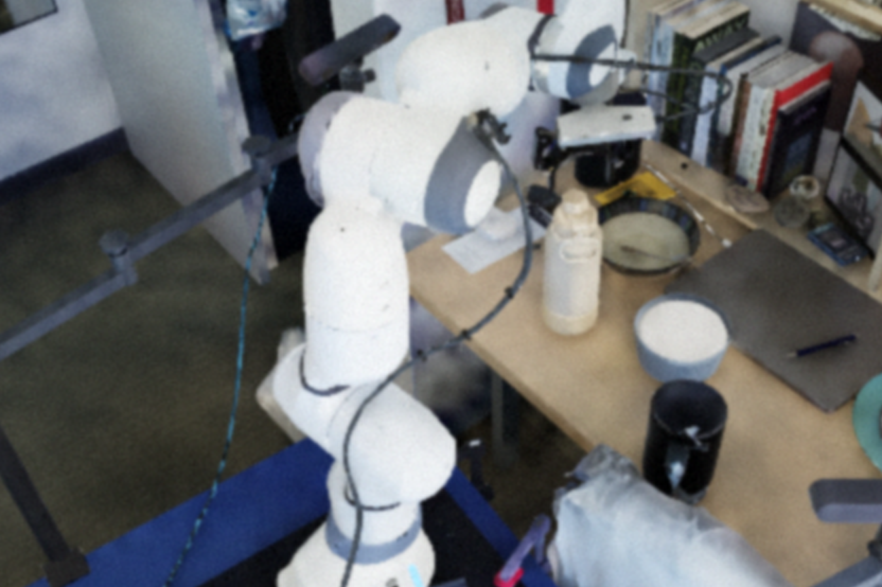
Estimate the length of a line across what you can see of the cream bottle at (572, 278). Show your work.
Real size ≈ 8.8 cm
Opposite edges: (544, 277), (599, 279)
Apparent size = √((599 − 544)² + (279 − 277)²) = 55 px
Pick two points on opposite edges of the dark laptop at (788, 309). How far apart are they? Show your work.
Real size ≈ 35.0 cm
Opposite edges: (714, 256), (878, 375)
Apparent size = √((878 − 714)² + (375 − 256)²) = 203 px
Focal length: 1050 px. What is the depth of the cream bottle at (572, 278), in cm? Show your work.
Distance = focal length × real size ÷ apparent size = 1050 × 8.8 ÷ 55 = 168.0 cm
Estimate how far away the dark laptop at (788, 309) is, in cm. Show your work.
Distance = focal length × real size ÷ apparent size = 1050 × 35.0 ÷ 203 = 181.0 cm
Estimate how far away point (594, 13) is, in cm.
133.8
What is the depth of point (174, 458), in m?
2.626
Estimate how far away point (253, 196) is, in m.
2.876
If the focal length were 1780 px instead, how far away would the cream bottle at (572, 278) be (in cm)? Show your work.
Distance = focal length × real size ÷ apparent size = 1780 × 8.8 ÷ 55 = 284.8 cm
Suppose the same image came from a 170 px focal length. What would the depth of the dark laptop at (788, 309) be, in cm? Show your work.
Distance = focal length × real size ÷ apparent size = 170 × 35.0 ÷ 203 = 29.3 cm
